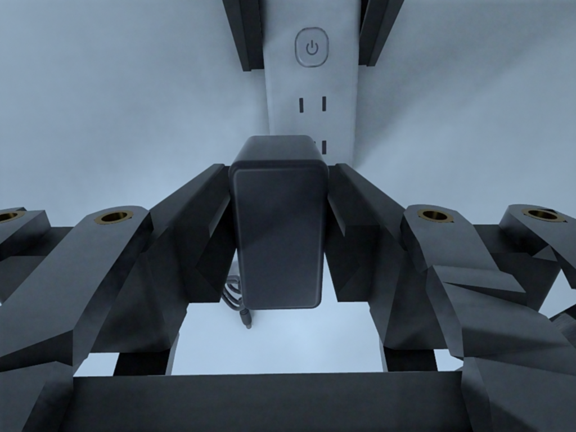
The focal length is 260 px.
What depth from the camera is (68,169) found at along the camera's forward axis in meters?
0.19

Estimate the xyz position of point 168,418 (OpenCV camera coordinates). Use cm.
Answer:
(-1.0, 1.7, 2.2)

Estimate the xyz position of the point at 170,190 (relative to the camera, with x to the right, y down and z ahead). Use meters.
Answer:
(-0.089, -0.019, 0.197)

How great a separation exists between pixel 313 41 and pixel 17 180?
0.746 feet

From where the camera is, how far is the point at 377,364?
0.29 metres

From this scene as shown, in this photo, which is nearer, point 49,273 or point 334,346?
point 49,273

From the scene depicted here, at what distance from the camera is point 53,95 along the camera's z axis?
0.551ft

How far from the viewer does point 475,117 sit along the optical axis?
0.18 m

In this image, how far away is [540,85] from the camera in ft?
0.57

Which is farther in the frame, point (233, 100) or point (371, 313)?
point (233, 100)

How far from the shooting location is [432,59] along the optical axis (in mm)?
166

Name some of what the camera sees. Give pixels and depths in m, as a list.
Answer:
- black power adapter cable (247, 321): 0.241 m

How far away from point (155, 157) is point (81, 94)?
2.21 inches

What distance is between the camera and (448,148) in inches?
7.49

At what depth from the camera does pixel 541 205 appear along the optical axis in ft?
0.70

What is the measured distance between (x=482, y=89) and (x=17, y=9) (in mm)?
289

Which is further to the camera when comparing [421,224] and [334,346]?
[334,346]

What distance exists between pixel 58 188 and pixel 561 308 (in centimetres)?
46.6
